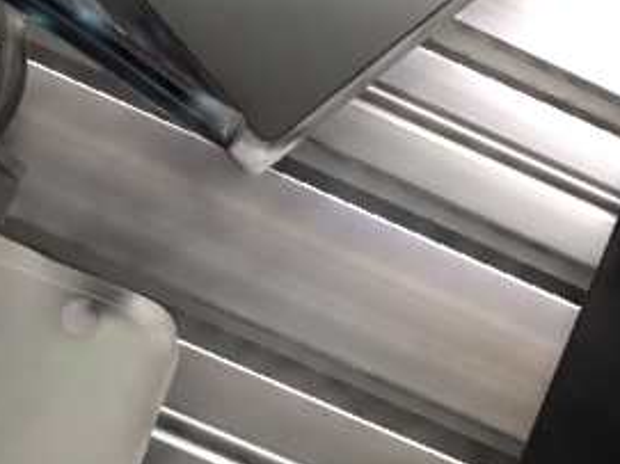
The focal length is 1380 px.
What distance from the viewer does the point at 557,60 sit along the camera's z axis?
0.973 ft

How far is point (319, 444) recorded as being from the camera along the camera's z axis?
255 millimetres

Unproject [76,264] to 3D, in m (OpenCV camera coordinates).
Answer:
(-0.045, 0.006, 0.266)

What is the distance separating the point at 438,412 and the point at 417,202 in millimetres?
44

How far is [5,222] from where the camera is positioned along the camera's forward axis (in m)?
0.264

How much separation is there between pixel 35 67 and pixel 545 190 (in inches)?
4.17

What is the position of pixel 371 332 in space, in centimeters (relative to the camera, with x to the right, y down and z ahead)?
(1.2, 1.9, 26.5)

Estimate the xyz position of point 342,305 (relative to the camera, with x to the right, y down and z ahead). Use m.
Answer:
(0.006, 0.014, 0.265)

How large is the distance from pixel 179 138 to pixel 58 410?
8.7cm

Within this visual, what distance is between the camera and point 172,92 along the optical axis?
0.241 m

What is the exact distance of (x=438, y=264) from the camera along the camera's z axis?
0.273 m

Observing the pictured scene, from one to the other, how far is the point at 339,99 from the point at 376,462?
0.231ft

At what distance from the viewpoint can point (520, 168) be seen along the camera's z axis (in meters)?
0.289

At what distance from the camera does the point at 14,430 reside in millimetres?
193

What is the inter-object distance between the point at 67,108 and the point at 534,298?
3.91 inches

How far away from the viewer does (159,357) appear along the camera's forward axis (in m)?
0.203

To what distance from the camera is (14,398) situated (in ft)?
0.637
